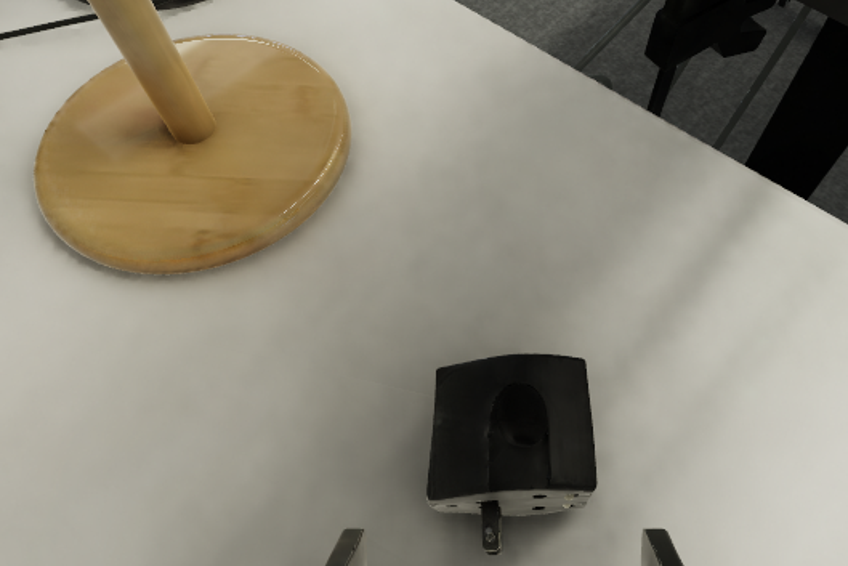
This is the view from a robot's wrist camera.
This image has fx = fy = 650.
Gripper frame: the wooden holder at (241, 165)'s up/down offset from the tool axis (inches)? No need to be exact.
You need 5 inches up.

In order to align with the wooden holder, should the arm translate left or right?
left

How far in front of the tool tip does the wooden holder sit along the gripper's pointing direction, ignoring sideways offset (inches)? No need to be exact.
Roughly 6 inches.

What is the current distance between the fingertips and the travel adapter (inches)? No need to be exact.
Distance is 2 inches.

What distance lies between the point at (597, 531) and the tips of the gripper (inches)? No need to be exact.
About 3 inches from the point at (597, 531).

Should the end effector go left or right so it's aligned with the point at (47, 561)?
Easy: left.

How far forward is the point at (47, 561), measured from the fingertips along where the gripper points (inches)? No need to be exact.
The point at (47, 561): 2 inches.

